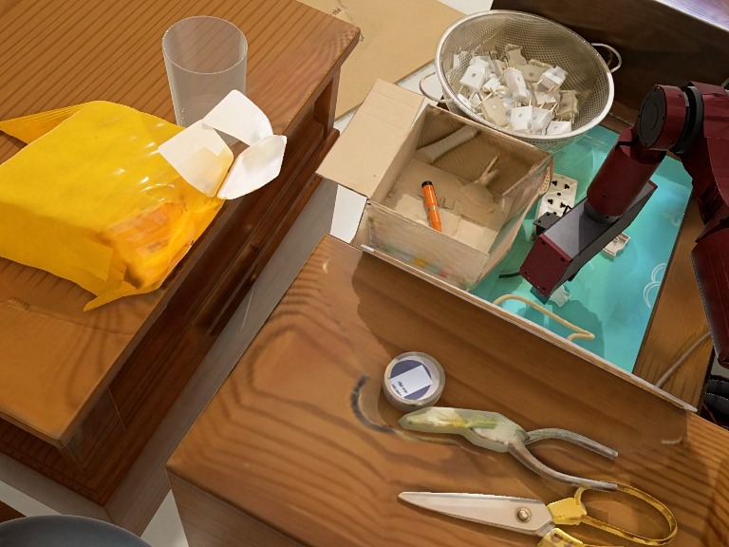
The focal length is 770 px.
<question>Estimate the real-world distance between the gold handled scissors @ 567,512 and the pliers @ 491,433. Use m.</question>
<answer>Looks like 0.087m.</answer>
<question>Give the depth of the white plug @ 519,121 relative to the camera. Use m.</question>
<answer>Looks like 1.039m.</answer>
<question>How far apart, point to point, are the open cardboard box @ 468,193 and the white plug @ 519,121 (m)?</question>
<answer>My estimate is 0.123m.</answer>
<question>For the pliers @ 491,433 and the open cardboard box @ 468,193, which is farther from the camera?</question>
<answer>The open cardboard box sits farther back.</answer>
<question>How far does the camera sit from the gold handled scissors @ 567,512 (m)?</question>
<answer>Maybe 0.638m.</answer>
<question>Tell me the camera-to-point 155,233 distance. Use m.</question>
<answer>0.673m from the camera.</answer>
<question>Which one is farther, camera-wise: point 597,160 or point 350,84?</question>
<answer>Point 350,84 sits farther back.</answer>
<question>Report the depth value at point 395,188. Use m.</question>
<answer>That's 1.010m.</answer>
